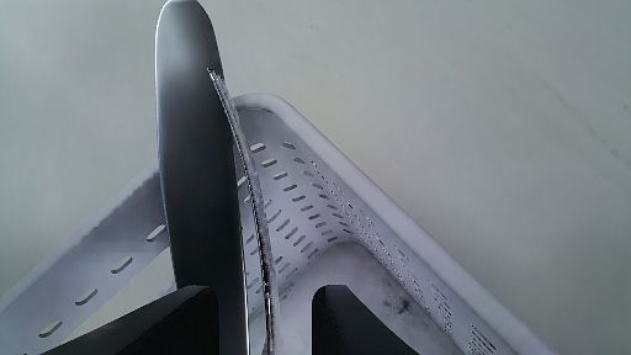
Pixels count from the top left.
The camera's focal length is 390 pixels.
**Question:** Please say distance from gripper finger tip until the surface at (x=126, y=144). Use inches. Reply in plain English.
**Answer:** The surface at (x=126, y=144) is located 8.1 inches from the end effector's fingertips.

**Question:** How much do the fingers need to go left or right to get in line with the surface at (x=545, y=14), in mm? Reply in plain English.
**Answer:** To line the gripper up with the surface at (x=545, y=14), it needs to move 115 millimeters to the right.

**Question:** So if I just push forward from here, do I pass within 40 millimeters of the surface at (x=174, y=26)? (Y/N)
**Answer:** N

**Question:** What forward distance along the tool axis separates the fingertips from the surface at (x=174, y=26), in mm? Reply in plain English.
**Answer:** The gripper's remaining advance to be level with the surface at (x=174, y=26) is 28 millimeters.

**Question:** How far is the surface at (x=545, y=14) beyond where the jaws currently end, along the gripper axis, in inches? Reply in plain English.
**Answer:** For the fingertips to be even with the surface at (x=545, y=14), the arm must advance 4.8 inches.

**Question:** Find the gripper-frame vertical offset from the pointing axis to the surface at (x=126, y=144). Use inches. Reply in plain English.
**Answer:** For the arm to point straight at the surface at (x=126, y=144), its up/down shift in the gripper's own frame is 1.0 inches up.

